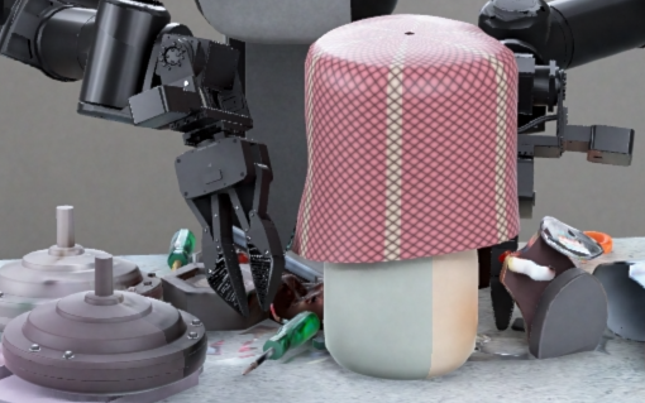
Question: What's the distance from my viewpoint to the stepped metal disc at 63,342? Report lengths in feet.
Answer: 12.1 feet

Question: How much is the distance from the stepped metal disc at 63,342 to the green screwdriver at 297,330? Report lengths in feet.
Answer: 1.0 feet

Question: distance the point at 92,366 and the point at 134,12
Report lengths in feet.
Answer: 1.4 feet

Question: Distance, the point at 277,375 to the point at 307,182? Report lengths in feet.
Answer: 0.6 feet

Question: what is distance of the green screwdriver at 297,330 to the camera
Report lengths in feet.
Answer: 12.8 feet

